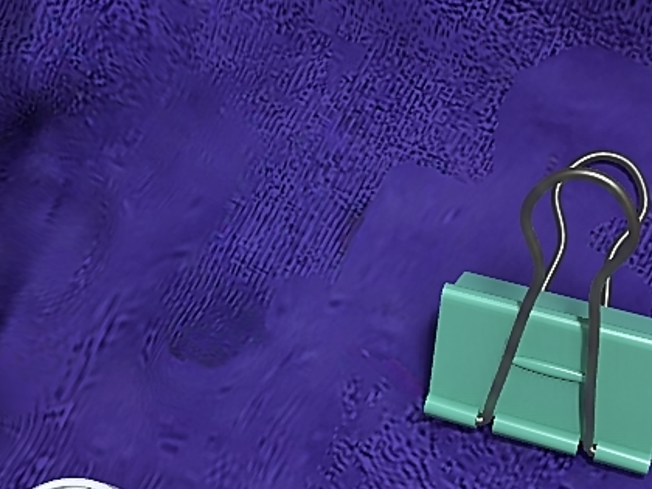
the spot at [511, 235] depth (from camera) (m)	0.215
distance from camera to the green binder clip near [544, 367] (m)	0.191
Euclidean distance the green binder clip near [544, 367] to the spot at [527, 478] (m)	0.024
the spot at [527, 478] z distance from camera (m)	0.202
range the spot at [511, 235] to the spot at [283, 449] (m)	0.058
